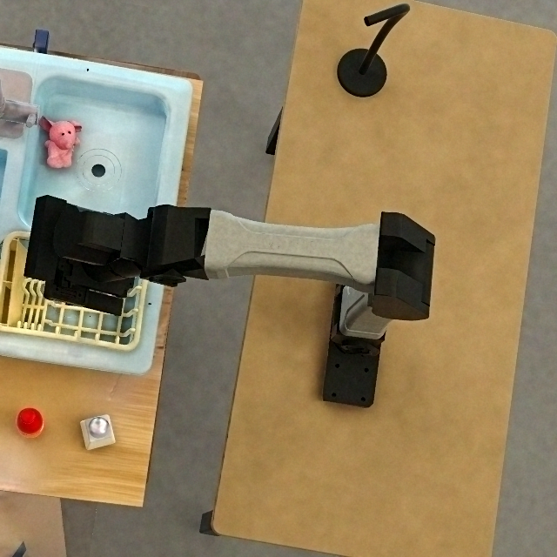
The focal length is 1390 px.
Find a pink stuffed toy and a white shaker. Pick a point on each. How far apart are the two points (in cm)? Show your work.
Pink stuffed toy: pixel (60, 135), depth ≈ 181.1 cm
White shaker: pixel (95, 427), depth ≈ 172.6 cm
Difference in the image plane ≈ 37.7 cm
Depth difference = 181.1 − 172.6 = 8.5 cm
Straight-line distance = √(difference in the image plane² + depth difference²) = √(37.7² + 8.5²) = 38.6 cm
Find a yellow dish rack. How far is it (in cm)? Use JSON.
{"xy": [8, 294], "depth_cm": 176.6}
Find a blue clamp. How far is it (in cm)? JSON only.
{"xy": [39, 42], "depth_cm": 184.4}
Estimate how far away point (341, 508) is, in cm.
185.2
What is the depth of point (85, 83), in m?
1.807
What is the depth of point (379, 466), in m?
1.871
